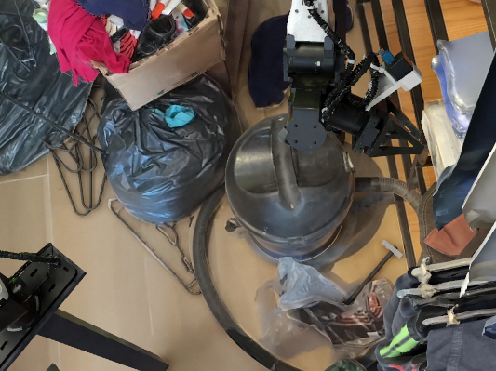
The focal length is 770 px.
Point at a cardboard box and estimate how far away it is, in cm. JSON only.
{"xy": [136, 88], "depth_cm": 188.7}
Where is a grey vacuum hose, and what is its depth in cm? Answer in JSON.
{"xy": [234, 332], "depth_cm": 202.7}
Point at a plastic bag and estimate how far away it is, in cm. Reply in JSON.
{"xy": [363, 324], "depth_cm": 203.7}
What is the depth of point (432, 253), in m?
1.577
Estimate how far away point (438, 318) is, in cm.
106.1
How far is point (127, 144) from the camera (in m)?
1.994
